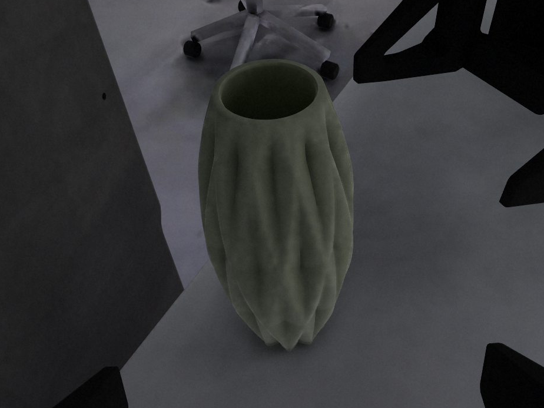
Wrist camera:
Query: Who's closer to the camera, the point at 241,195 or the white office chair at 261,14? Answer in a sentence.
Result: Pretty sure it's the point at 241,195.
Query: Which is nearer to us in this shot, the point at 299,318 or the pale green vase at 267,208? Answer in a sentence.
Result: I'd say the pale green vase at 267,208.
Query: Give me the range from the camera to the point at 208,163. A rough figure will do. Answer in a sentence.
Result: The point at 208,163 sits about 15 cm away.
